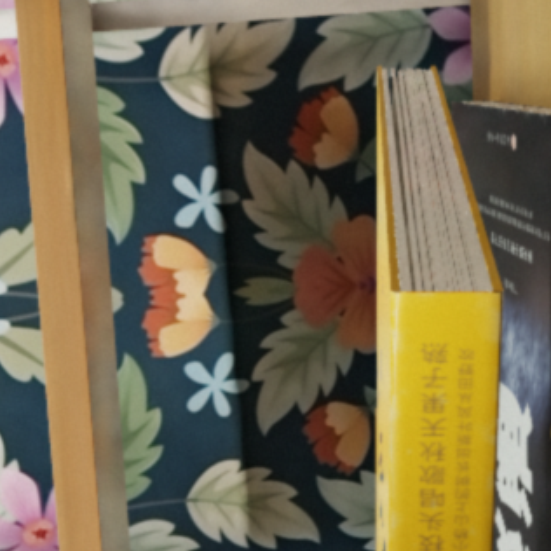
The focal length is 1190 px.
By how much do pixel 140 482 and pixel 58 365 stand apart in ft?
1.029

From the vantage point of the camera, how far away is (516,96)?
1.500 feet

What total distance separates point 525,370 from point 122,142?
0.909ft

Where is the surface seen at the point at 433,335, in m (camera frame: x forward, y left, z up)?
(0.129, -0.017, -0.007)

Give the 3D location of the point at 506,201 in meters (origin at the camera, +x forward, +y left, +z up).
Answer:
(0.391, -0.077, 0.025)

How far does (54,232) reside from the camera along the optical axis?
0.314m

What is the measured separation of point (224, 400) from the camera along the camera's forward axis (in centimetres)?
61.6

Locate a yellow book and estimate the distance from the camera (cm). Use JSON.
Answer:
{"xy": [445, 300], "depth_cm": 12.8}

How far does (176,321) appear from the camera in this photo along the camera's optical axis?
0.608 m

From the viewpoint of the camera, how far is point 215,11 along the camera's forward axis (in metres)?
0.507

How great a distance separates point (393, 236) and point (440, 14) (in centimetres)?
46.6

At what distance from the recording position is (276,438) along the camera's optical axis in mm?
622

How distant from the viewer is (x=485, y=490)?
0.443 feet

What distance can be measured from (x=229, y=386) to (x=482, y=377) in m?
0.489

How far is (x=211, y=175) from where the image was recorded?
0.596m
